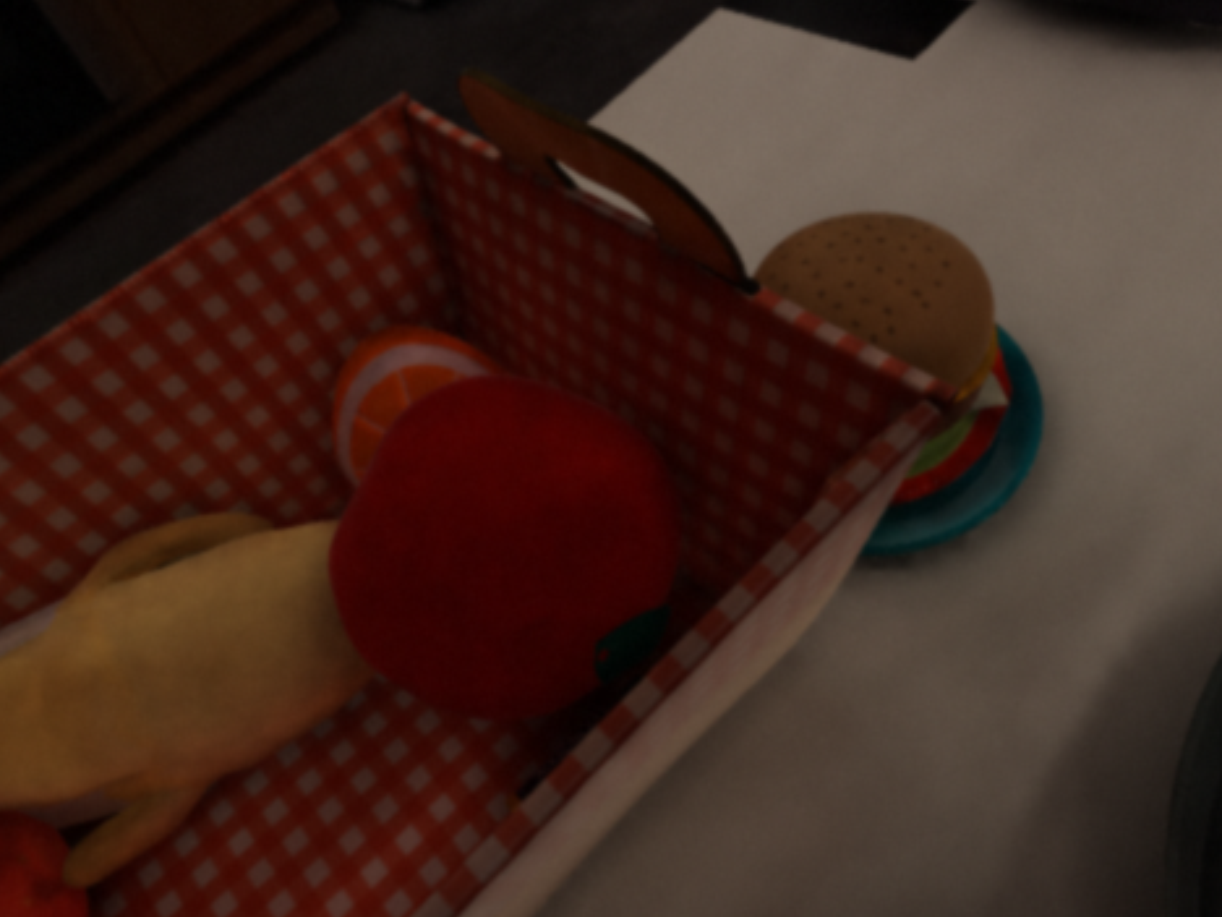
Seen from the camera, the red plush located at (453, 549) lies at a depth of 19.0cm.
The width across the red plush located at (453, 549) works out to 7.6cm.
